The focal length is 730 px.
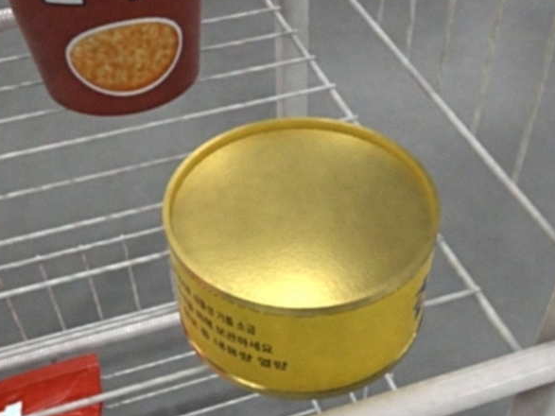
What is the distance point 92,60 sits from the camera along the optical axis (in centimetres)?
27.2

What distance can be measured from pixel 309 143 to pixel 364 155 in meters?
0.017

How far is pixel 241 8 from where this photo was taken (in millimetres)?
1003

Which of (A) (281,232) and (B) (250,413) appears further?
(B) (250,413)

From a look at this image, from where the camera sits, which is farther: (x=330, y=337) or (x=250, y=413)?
(x=250, y=413)

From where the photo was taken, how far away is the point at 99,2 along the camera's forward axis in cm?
25.4

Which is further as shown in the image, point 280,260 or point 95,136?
point 95,136

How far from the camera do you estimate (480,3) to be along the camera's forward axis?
100.3cm

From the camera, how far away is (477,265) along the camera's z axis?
66.4 cm

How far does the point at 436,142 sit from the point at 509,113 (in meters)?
0.101

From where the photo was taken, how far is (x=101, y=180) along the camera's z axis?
29.63 inches

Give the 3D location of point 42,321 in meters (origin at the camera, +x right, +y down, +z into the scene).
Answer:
(-0.202, 0.098, 0.622)

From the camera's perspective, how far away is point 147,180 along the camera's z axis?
0.752 metres

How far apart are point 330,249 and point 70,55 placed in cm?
14.1

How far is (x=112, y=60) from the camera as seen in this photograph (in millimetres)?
273

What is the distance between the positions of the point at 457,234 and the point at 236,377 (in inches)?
20.63

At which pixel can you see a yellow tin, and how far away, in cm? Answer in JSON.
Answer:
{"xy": [315, 258], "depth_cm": 18.6}

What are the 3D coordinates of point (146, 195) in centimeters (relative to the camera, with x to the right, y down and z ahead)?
(-13.2, -1.3, 73.5)
